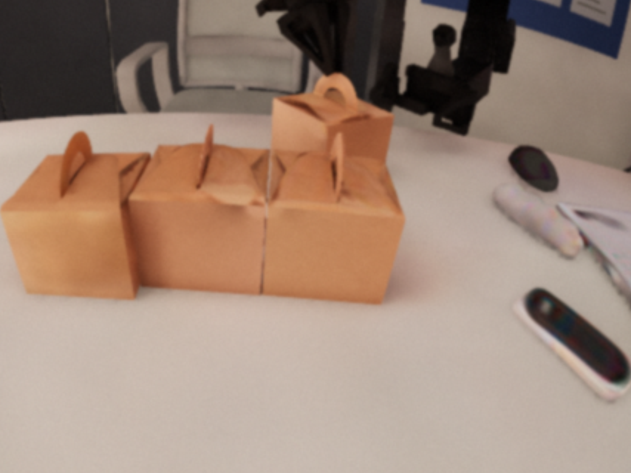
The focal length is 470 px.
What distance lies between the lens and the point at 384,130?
0.514 metres

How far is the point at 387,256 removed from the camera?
1.128 ft

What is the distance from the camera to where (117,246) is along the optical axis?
1.010ft

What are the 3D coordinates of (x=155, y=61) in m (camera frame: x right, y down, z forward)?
(-0.551, -0.657, 1.563)

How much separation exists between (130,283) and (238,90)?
4.826ft

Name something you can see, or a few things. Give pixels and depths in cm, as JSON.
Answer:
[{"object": "brown box", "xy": [203, 204], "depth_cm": 31.2}, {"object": "black computer mouse", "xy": [546, 173], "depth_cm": 60.7}]

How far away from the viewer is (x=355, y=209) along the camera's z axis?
32.4 cm

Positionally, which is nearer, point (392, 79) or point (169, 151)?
point (169, 151)

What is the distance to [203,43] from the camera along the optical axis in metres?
1.597

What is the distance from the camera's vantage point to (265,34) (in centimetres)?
160.7

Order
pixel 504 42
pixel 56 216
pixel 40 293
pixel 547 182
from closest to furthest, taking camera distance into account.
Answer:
pixel 56 216 < pixel 40 293 < pixel 547 182 < pixel 504 42

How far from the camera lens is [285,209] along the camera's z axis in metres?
0.318

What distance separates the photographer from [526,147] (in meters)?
0.656

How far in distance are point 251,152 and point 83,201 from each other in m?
0.141

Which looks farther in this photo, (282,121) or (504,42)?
(504,42)

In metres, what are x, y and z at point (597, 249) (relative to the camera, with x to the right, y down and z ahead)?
(0.331, 0.003, 0.482)

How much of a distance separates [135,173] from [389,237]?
196 mm

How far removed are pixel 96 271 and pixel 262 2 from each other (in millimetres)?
338
